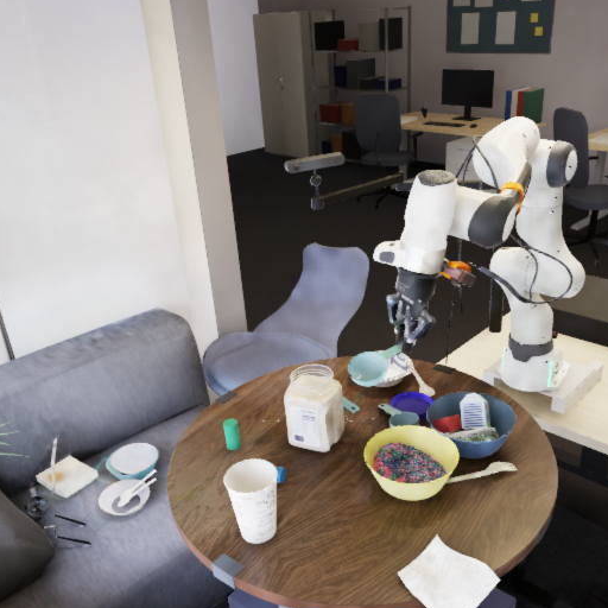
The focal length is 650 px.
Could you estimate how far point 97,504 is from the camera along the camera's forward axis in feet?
7.165

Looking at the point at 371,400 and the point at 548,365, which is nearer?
the point at 371,400

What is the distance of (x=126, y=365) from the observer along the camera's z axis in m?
2.517

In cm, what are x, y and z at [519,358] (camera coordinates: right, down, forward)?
(60.2, 15.1, 178.8)

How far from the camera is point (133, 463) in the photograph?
91.08 inches

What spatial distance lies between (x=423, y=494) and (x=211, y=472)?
42.3cm

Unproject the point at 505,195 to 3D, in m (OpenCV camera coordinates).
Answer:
(0.380, -0.205, 1.223)

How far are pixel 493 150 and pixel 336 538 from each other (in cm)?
83.5

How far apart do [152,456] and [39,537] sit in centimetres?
49.5

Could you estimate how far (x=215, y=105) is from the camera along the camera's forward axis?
9.333 feet

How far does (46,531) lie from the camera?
208.2cm

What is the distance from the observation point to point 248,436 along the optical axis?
1.386 m

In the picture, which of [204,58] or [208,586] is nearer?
[208,586]

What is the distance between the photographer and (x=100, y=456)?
7.958ft

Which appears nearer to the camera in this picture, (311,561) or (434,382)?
(311,561)

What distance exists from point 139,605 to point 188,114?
6.219 feet

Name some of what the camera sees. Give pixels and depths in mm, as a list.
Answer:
- clear container (304, 418): 1289 mm
- white paper napkin (455, 574): 997 mm
- yellow bowl (441, 445): 1232 mm
- teal utensil (373, 362): 1326 mm

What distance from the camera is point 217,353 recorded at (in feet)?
10.061
